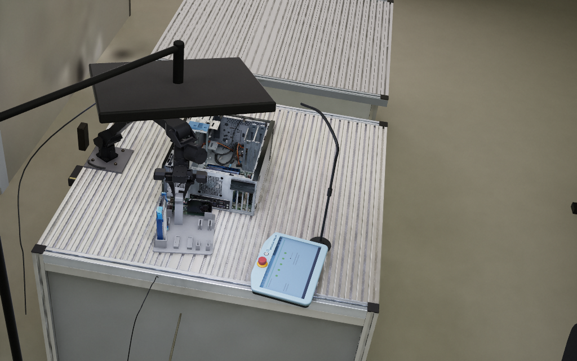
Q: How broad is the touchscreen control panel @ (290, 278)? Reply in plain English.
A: I'd estimate 23 cm.
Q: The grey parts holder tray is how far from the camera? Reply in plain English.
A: The grey parts holder tray sits about 266 cm away.
